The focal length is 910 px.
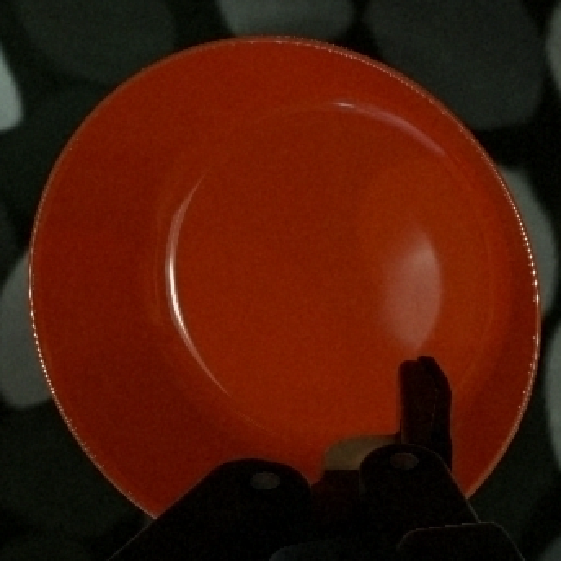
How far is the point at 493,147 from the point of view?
0.752 feet

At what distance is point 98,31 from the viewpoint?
252 millimetres

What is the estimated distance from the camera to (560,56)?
21.6 cm

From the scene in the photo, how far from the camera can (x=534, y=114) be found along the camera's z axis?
22.1 cm

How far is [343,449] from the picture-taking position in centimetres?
13.4

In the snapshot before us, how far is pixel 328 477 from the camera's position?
4.96 inches

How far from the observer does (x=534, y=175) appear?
0.226 metres

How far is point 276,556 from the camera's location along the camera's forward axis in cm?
11.1

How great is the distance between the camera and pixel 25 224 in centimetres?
25.8
